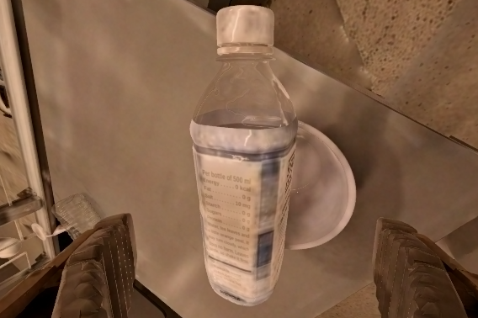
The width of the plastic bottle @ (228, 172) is 61 millimetres.
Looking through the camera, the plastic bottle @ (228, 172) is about 112 millimetres away.
